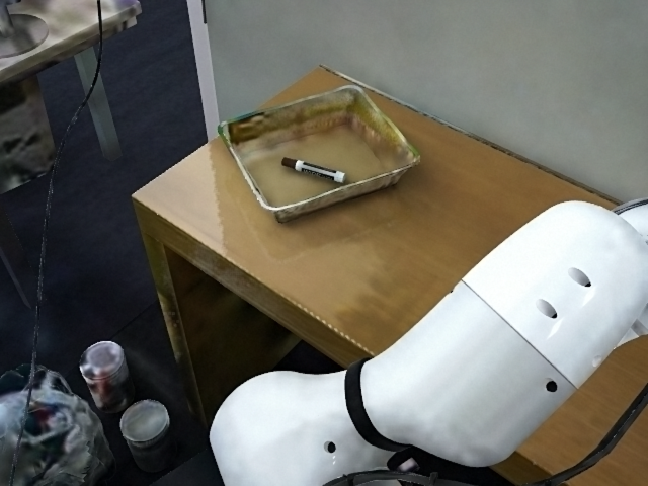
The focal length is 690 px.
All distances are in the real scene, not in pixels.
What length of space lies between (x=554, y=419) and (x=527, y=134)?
0.551m

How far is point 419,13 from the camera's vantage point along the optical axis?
125.6cm

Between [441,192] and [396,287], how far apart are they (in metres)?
0.236

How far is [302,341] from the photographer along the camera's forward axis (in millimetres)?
1973

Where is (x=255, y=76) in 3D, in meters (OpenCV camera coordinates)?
(-0.166, -0.403, 1.673)

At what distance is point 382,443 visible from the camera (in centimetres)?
49.6

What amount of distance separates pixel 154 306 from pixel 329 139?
0.975m

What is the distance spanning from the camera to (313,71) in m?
1.480

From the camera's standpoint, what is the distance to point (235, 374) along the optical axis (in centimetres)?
174.2

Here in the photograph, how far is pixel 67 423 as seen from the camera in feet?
4.898

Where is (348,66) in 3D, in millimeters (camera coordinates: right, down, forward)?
(52, -371, 1450)

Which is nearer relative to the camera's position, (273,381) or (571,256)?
(571,256)

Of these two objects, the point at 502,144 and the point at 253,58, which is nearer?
the point at 502,144

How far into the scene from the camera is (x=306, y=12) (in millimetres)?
1438

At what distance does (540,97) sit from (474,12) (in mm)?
185

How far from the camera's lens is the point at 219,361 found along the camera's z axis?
1641mm

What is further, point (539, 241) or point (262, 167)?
point (262, 167)
